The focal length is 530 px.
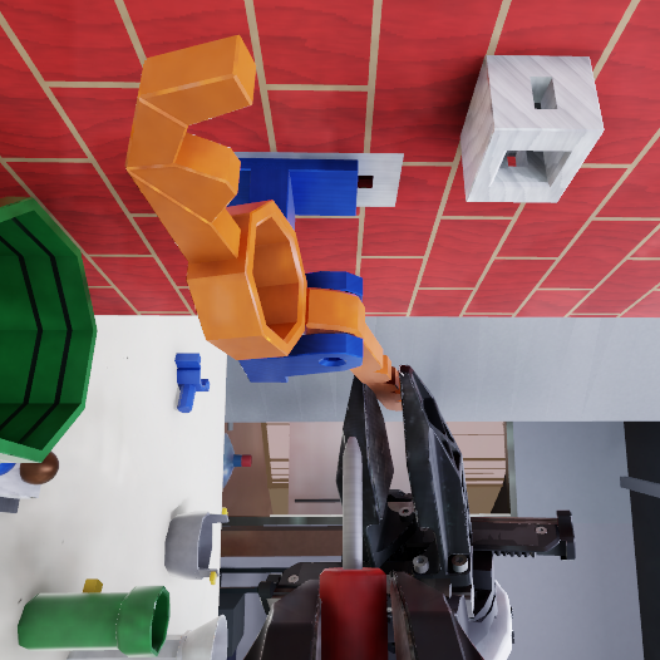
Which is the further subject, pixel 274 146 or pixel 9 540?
pixel 9 540

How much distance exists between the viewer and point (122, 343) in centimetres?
35.7

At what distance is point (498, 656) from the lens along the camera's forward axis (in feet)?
0.596

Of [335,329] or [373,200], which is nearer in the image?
[335,329]

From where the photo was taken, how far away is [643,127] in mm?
129

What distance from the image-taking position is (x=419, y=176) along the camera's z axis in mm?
148

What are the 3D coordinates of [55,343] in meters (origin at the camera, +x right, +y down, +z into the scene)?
(-0.084, 0.004, 0.166)

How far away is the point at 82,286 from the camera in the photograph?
16.2 cm

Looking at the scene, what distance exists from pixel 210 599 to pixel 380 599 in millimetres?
568

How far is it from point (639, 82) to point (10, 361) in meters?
0.182

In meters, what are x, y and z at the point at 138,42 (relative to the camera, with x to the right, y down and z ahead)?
(-0.038, -0.058, 0.111)

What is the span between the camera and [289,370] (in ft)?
0.427

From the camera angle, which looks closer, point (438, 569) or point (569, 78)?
point (569, 78)

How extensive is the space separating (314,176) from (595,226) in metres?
0.094

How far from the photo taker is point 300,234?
0.176 m

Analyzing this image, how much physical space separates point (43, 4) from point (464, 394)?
117.7 centimetres

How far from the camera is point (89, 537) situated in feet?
1.005
